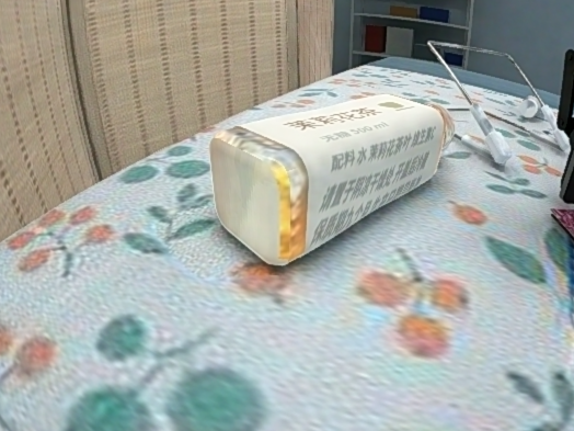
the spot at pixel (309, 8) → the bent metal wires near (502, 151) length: 1.23 metres.
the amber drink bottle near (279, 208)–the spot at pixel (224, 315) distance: 0.05 metres.
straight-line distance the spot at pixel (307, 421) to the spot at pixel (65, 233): 0.17 metres.
